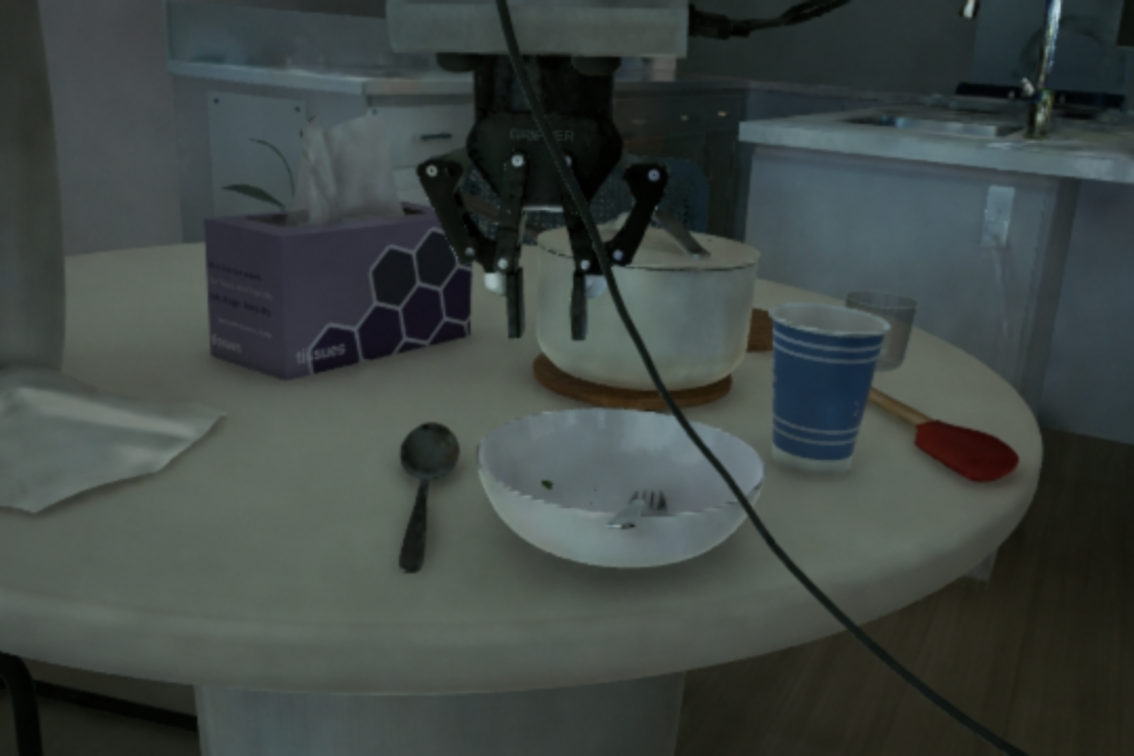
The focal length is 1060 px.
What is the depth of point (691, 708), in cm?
179.9
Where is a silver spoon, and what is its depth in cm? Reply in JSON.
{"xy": [431, 458], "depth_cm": 74.7}
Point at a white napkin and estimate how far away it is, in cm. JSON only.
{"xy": [76, 442], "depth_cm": 69.1}
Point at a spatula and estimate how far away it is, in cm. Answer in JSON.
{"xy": [983, 454], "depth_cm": 83.7}
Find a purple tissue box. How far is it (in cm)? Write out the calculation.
Pixel: (397, 259)
Opposite edges: (302, 148), (354, 362)
Apparent span = √((354 - 302)² + (362 - 148)²) = 220 px
True span ≈ 19.3 cm
Distance = focal length × true span / apparent span = 1060 × 19.3 / 220 = 93.0 cm
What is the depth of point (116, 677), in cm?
176.6
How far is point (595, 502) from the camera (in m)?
0.692
